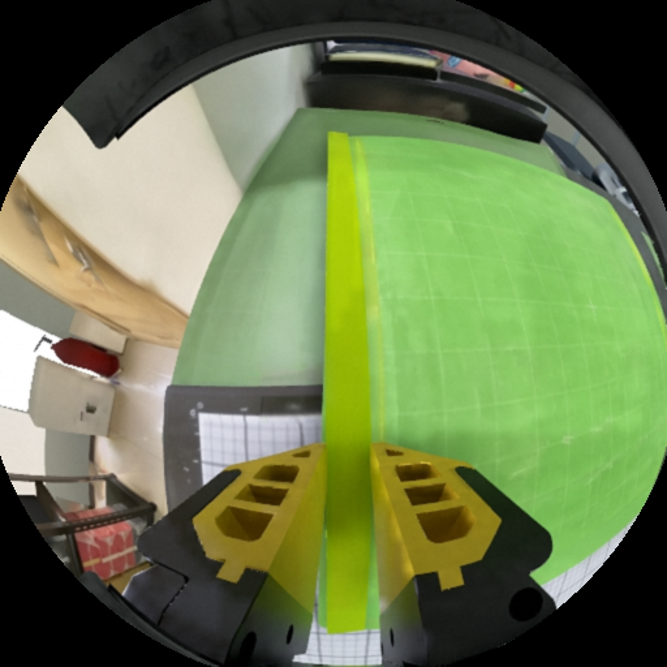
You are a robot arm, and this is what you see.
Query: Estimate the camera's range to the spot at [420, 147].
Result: 0.154 m.
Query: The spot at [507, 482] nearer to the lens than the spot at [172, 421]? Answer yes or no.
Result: Yes.
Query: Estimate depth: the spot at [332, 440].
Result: 0.086 m.
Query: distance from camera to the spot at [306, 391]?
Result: 0.103 m.
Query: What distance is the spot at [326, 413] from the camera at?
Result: 0.090 m.
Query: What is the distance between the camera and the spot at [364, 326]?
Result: 0.104 m.
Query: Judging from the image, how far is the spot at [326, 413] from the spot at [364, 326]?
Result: 0.040 m.
